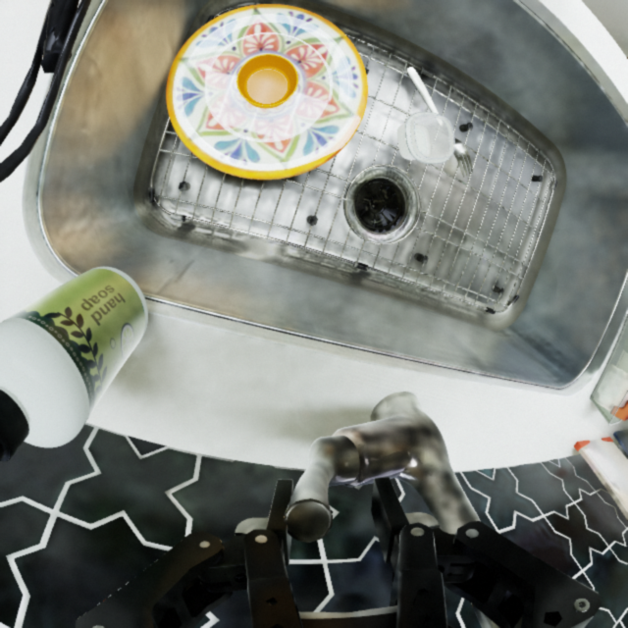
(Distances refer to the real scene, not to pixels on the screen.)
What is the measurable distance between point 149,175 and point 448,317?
0.51m

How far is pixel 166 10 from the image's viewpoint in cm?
19.7

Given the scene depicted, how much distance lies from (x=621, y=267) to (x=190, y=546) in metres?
0.60

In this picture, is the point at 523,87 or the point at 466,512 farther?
the point at 523,87

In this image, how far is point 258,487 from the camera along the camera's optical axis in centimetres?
24.8

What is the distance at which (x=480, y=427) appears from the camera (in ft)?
1.02

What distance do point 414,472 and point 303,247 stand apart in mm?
319

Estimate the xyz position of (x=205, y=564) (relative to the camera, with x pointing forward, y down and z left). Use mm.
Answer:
(69, 77, 33)

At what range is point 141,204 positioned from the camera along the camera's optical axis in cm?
36.3

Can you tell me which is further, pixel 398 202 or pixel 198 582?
pixel 398 202

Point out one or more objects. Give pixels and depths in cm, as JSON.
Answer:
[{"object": "patterned plate", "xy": [331, 88], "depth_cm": 33.5}, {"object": "faucet", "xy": [378, 444], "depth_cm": 19.0}, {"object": "sink grid", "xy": [362, 266], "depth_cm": 44.6}, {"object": "bottle", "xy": [105, 309], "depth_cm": 14.4}, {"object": "plastic cup", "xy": [435, 129], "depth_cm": 36.1}]

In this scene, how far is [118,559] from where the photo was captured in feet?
0.44

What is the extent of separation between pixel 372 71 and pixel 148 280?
16.45 inches

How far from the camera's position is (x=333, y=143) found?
0.36 metres

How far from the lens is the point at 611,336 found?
1.068 ft

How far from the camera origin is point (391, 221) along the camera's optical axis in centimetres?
47.9

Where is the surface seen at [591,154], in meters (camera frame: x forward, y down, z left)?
(0.338, -0.282, -0.490)

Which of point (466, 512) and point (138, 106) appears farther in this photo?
point (138, 106)
